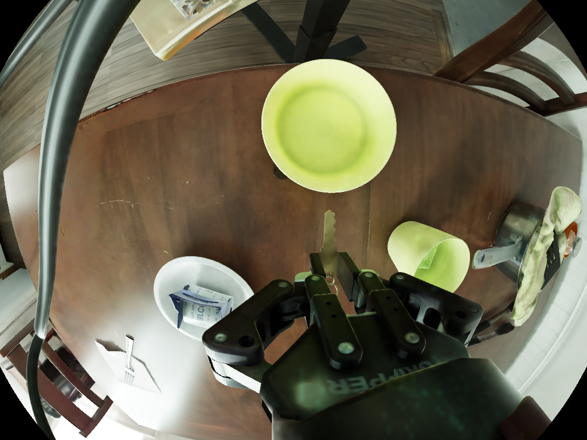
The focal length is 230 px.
measured depth of the yellow-green bowl near (x=334, y=131) = 0.220 m
pixel (x=473, y=234)/the key near (x=331, y=255) farther from lens = pixel (x=473, y=234)
camera range to the steel pot near (x=520, y=229) = 0.216 m
the yellow-green bowl near (x=334, y=131) ↔ the key near (x=331, y=255) distance = 0.132 m
shallower of the tape dispenser near (x=194, y=309) and the kitchen utensils near (x=491, y=320) = the tape dispenser
the light green cloth near (x=533, y=259) camera range = 0.184 m
sensor-to-pixel (x=320, y=267) distance = 0.141 m
